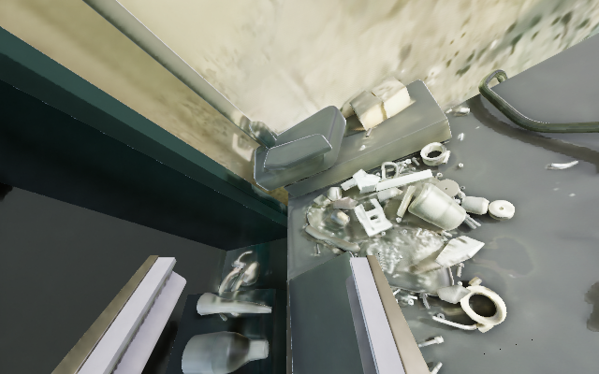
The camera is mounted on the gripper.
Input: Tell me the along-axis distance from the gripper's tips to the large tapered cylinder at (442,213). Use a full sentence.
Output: Looking down the gripper's axis, the fingertips are behind the large tapered cylinder at (442,213) by 67 millimeters.
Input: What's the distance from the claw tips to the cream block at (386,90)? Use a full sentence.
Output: The gap between the jaw tips and the cream block at (386,90) is about 267 millimeters.
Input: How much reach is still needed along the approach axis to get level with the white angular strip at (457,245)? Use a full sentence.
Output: Along where the gripper points, the separation between its tips and the white angular strip at (457,245) is 49 millimeters.
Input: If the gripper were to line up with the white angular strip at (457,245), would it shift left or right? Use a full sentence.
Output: From the hand's current position, the white angular strip at (457,245) is to the right.
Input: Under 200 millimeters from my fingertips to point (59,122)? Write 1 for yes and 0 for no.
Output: 0
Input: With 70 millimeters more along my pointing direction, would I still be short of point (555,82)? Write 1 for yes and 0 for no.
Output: 1
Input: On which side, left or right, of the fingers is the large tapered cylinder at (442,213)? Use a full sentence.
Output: In the photo, the large tapered cylinder at (442,213) is found to the right of the gripper.
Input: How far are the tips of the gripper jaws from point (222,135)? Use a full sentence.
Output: The gap between the jaw tips and point (222,135) is about 300 millimeters.
